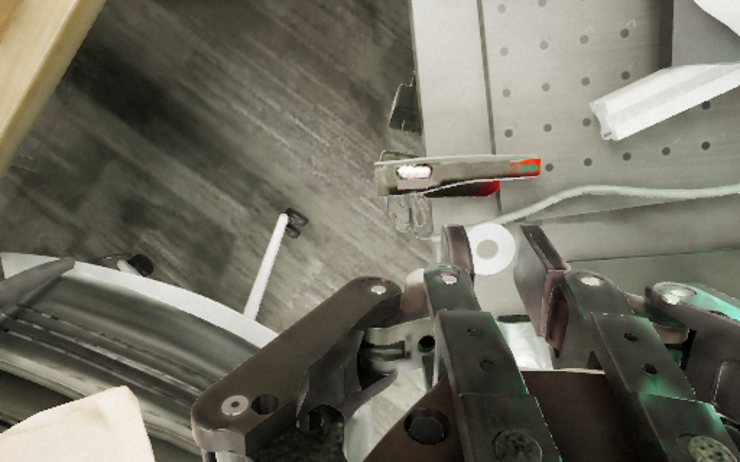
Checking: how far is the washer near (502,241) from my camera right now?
16.9 centimetres

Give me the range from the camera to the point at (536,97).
31.7 centimetres

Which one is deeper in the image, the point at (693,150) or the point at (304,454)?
the point at (693,150)

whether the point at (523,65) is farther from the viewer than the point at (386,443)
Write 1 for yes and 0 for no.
1

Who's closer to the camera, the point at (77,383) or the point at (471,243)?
the point at (471,243)

